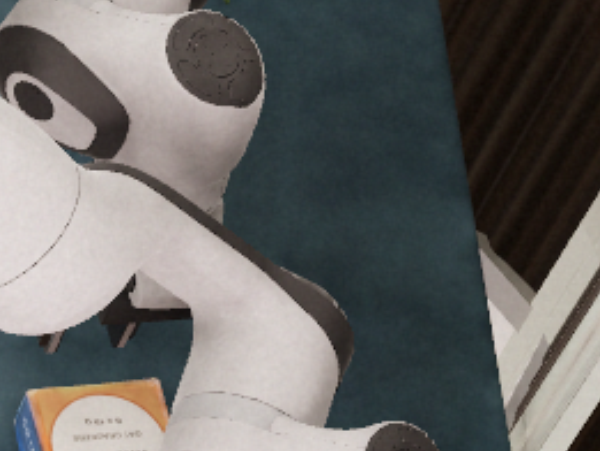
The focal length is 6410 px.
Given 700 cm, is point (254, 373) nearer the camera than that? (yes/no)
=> Yes.
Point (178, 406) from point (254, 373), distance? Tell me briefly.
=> About 5 cm.
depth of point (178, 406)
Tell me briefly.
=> The depth is 407 cm.
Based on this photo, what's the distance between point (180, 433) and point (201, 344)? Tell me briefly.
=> Around 7 cm.
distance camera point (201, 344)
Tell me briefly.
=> Roughly 409 cm from the viewpoint.
